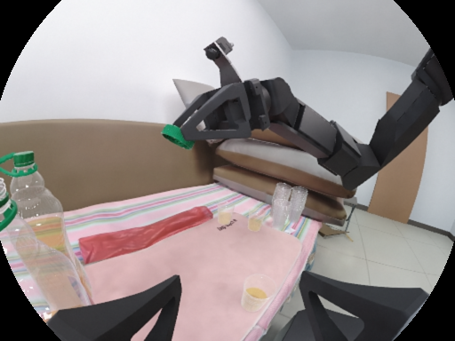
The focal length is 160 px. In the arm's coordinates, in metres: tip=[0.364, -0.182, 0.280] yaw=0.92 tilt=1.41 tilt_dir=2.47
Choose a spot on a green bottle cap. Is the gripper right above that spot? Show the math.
Green bottle cap: at (171, 132)
Going straight down, the gripper lands: below the picture
Error right in the picture ≈ -0.078 m
Error up in the picture ≈ 0.096 m
Picture right, in the arm's axes = (cos(yaw), sin(yaw)) = (cos(0.92), sin(0.92)) = (0.606, 0.796)
Picture up, in the arm's axes = (-sin(yaw), cos(yaw)) = (-0.796, 0.606)
Move = error right · picture right + error up · picture up = -0.078 · (0.606, 0.796) + 0.096 · (-0.796, 0.606) = (-0.124, -0.004) m
Target = tip + move = (0.364, -0.182) + (-0.124, -0.004) = (0.240, -0.186) m
Distance to move = √((-0.124)² + (-0.004)²) = 0.124 m
Lined up (within 0.02 m)? 0.124 ≥ 0.02, so no
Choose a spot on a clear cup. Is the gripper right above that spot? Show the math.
Clear cup: at (256, 299)
Going straight down, the gripper lands: below the picture
Error right in the picture ≈ 0.068 m
Error up in the picture ≈ 0.105 m
Picture right, in the arm's axes = (cos(yaw), sin(yaw)) = (cos(0.92), sin(0.92)) = (0.606, 0.796)
Picture up, in the arm's axes = (-sin(yaw), cos(yaw)) = (-0.796, 0.606)
Move = error right · picture right + error up · picture up = 0.068 · (0.606, 0.796) + 0.105 · (-0.796, 0.606) = (-0.042, 0.118) m
Target = tip + move = (0.364, -0.182) + (-0.042, 0.118) = (0.322, -0.064) m
Distance to move = √((-0.042)² + 0.118²) = 0.125 m
Lined up (within 0.02 m)? 0.125 ≥ 0.02, so no
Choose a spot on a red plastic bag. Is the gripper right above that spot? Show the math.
Red plastic bag: at (124, 240)
Going straight down, the gripper lands: below the picture
Error right in the picture ≈ -0.277 m
Error up in the picture ≈ 0.261 m
Picture right, in the arm's axes = (cos(yaw), sin(yaw)) = (cos(0.92), sin(0.92)) = (0.606, 0.796)
Picture up, in the arm's axes = (-sin(yaw), cos(yaw)) = (-0.796, 0.606)
Move = error right · picture right + error up · picture up = -0.277 · (0.606, 0.796) + 0.261 · (-0.796, 0.606) = (-0.376, -0.062) m
Target = tip + move = (0.364, -0.182) + (-0.376, -0.062) = (-0.012, -0.244) m
Distance to move = √((-0.376)² + (-0.062)²) = 0.381 m
Lined up (within 0.02 m)? 0.381 ≥ 0.02, so no
